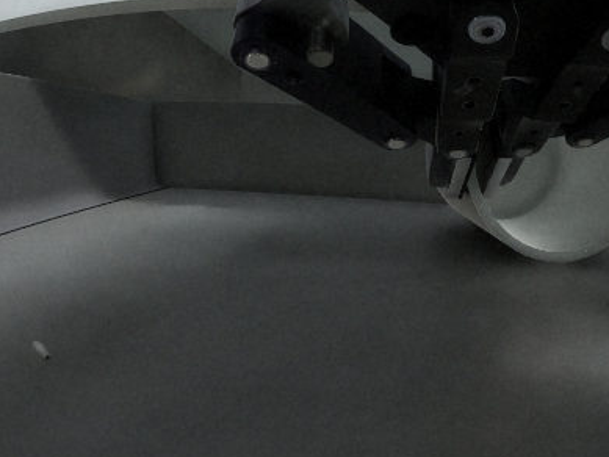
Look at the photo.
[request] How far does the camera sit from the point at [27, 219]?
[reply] 16.6 cm
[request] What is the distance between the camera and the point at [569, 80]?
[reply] 7.3 cm
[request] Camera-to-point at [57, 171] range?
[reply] 19.5 cm
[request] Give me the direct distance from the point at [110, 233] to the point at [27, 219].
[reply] 5.2 cm
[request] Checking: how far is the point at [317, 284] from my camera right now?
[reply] 11.0 cm
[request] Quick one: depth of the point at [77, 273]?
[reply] 10.6 cm
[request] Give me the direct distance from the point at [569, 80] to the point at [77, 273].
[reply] 12.9 cm
